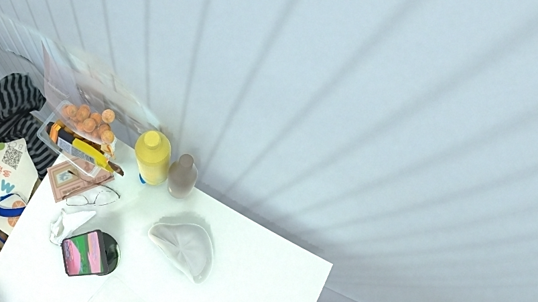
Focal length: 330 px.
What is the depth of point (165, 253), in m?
0.629
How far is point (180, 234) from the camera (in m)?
0.590
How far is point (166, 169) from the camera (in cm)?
64.0
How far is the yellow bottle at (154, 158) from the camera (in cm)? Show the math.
Physical size ~ 6.1 cm
Opposite edges: (136, 158), (170, 158)
Apparent size = 170 - 136 = 34 px
Distance from the camera = focal length * physical size / apparent size = 330 * 6.1 / 34 = 59.2 cm
